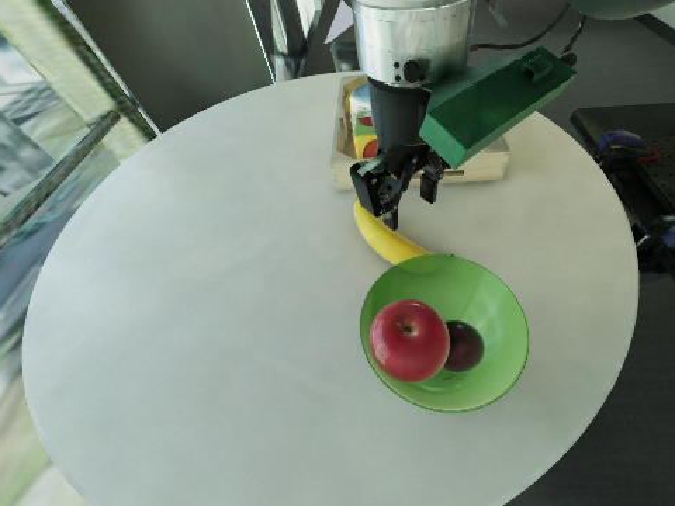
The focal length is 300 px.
**Question:** Between the spot at x=528, y=97 and the red apple seen at x=418, y=346, which is at greater depth?
**Answer:** red apple seen at x=418, y=346

**Question:** Looking at this photo, what's the depth of the spot at x=110, y=294, in meters? Just the number.
**Answer:** 0.481

**Question:** The spot at x=478, y=214 is how far from the camera, in meters? Just the number.
**Answer:** 0.442

**Question:** Which is farther away in this picture, the spot at x=578, y=340 or the spot at x=443, y=115?
**Answer:** spot at x=578, y=340

**Question:** How far off is the spot at x=263, y=148 from whoever took this picture, in meters? Just the number.
**Answer:** 0.644

